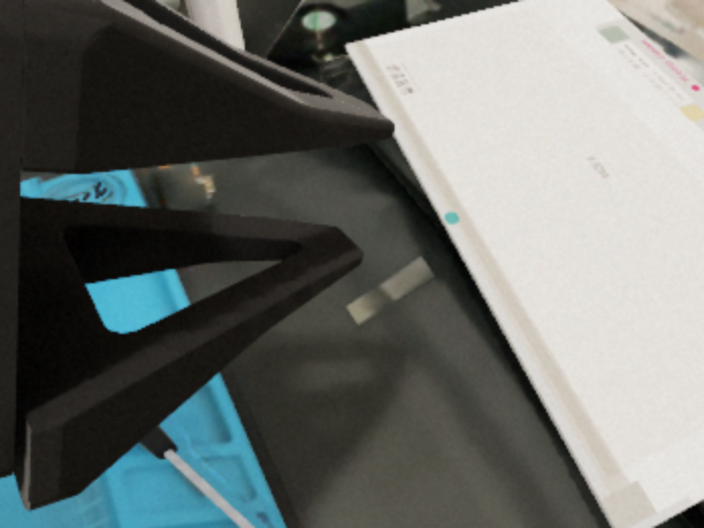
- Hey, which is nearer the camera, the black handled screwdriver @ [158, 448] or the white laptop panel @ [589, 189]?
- the black handled screwdriver
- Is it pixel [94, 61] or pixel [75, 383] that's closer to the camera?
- pixel [94, 61]
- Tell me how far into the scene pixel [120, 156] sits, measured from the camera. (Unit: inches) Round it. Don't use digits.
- three inches
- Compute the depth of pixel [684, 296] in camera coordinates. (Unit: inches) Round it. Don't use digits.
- nine inches
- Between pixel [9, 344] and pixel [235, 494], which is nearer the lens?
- pixel [9, 344]
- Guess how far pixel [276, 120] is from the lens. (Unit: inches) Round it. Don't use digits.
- four inches
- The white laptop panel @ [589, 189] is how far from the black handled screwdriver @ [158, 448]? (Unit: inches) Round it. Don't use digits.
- nine inches
